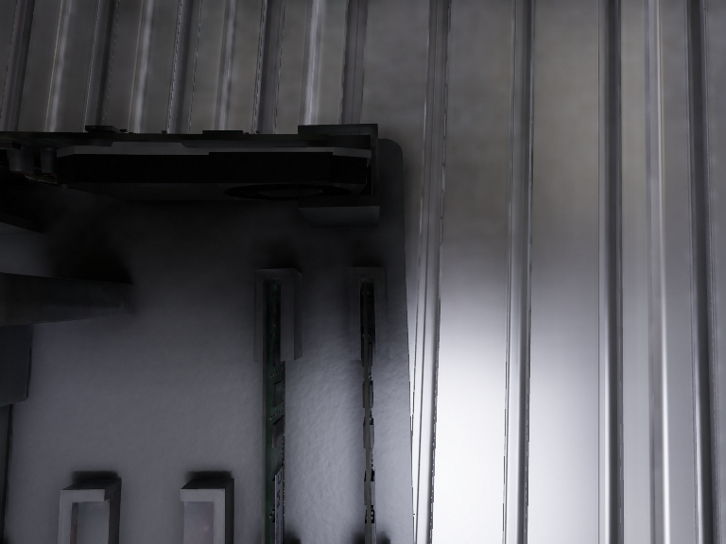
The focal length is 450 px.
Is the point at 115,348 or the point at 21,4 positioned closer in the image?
the point at 115,348

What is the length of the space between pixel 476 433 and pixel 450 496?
1.13 inches

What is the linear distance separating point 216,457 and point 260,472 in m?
0.019

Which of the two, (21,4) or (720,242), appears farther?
(21,4)

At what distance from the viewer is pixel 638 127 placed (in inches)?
8.07

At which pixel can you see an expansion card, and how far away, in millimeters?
(270, 159), 128 millimeters

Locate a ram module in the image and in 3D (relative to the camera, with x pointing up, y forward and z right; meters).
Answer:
(371,472), at (-0.077, 0.173, 0.003)

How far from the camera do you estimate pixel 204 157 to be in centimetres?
12.7

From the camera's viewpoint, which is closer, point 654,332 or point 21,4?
point 654,332

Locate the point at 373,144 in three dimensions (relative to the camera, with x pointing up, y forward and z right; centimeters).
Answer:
(4.6, 16.2, 0.4)

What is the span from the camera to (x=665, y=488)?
0.620 ft

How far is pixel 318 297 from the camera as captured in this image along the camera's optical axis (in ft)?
0.630

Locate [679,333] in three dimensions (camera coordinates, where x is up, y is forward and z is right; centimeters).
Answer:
(-2.7, 19.5, 13.7)

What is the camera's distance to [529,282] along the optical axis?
20.0cm

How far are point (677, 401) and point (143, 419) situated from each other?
226mm

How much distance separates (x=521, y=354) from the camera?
0.208 metres

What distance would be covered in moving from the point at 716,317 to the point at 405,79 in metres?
0.173

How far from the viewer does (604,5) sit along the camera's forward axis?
225 mm

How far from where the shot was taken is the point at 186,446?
0.187 m
